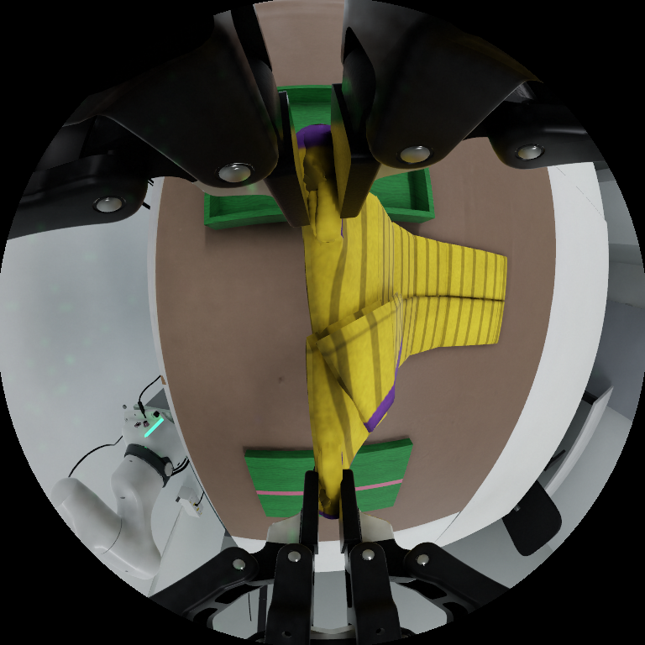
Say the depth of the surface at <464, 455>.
~406 mm.
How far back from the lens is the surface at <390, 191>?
~268 mm.
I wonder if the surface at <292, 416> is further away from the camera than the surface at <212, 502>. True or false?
False.
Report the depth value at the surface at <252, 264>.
~283 mm.
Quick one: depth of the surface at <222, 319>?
~296 mm.
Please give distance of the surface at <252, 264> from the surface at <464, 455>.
~613 mm.
